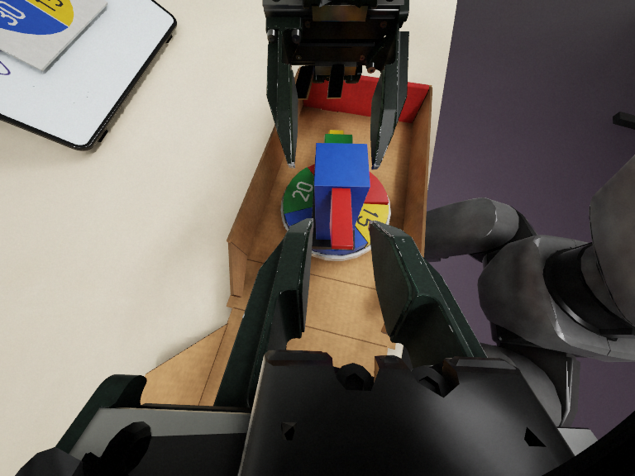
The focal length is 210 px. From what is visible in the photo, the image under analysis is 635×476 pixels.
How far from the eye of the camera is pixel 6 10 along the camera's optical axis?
0.229m

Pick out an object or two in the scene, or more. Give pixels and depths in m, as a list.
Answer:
- whiteboard (79, 92): 0.258 m
- red block (344, 214): 0.103 m
- round tray (350, 254): 0.200 m

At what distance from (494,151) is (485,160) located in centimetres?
9.6

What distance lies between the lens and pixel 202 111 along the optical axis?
0.954 ft

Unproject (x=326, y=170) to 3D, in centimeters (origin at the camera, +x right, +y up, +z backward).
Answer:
(0.5, 3.7, -11.4)

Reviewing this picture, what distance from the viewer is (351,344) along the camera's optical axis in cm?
18.1

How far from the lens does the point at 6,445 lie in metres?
0.160

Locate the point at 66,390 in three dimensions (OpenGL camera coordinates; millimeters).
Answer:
(-210, -128, -173)

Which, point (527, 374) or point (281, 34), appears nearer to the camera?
point (281, 34)

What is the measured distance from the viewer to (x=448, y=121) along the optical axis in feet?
4.330

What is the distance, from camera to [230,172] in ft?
0.828

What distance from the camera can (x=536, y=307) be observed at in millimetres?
228

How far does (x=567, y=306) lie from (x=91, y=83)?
0.615m

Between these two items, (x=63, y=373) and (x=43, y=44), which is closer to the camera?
(x=63, y=373)

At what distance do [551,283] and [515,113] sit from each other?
1741 mm

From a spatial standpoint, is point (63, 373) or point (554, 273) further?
point (554, 273)

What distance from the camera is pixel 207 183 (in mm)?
247

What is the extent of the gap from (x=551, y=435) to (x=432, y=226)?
1.346ft
